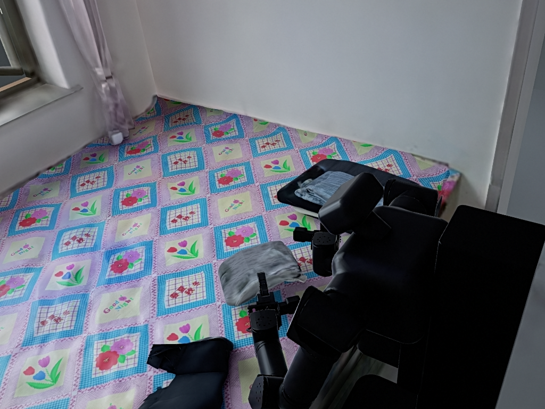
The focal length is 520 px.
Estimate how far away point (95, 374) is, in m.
1.687
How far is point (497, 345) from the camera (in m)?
1.083
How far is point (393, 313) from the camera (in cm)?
111.8
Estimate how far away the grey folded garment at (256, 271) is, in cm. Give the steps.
Actual span ≈ 28.3 cm
Opposite edges: (221, 284), (295, 258)
Span in pixels = √((295 − 221)² + (284 − 258)²) = 78 px
Depth = focal length × actual span ÷ span in pixels = 520 × 28.3 ÷ 78 = 188.7 cm
